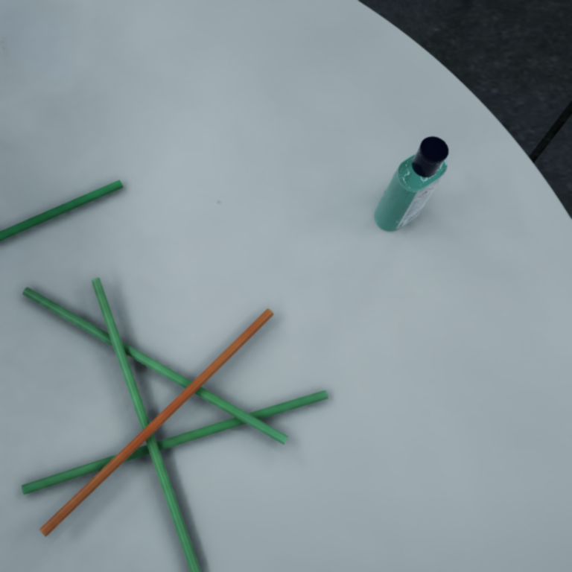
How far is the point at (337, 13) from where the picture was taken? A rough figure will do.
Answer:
Depth: 78 cm.
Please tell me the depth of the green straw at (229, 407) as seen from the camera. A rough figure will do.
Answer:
I'd estimate 60 cm.
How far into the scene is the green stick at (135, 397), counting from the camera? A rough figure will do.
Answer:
Close to 59 cm.
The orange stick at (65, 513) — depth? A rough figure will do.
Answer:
The orange stick at (65, 513) sits about 55 cm away.
